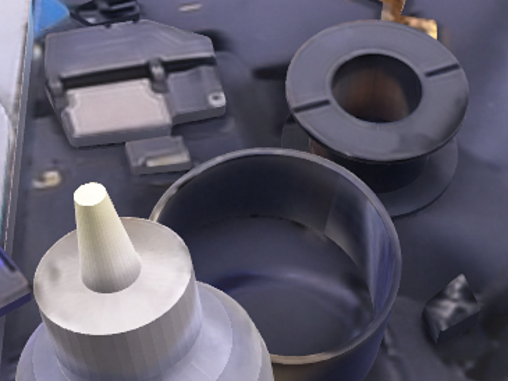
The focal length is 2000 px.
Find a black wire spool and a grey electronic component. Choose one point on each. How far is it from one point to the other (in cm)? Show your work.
Black wire spool: at (425, 130), depth ≈ 35.2 cm
Grey electronic component: at (149, 88), depth ≈ 38.1 cm
Offset in the image plane ≈ 4.7 cm
Depth offset = 38.1 - 35.2 = 2.9 cm
Distance = √(offset in the image plane² + depth offset²) = √(4.7² + 2.9²) = 5.5 cm
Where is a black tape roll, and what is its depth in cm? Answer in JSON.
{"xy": [312, 380], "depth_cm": 32.9}
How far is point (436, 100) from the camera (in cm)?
35.6
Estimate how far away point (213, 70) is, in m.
0.38
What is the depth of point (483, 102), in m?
0.38
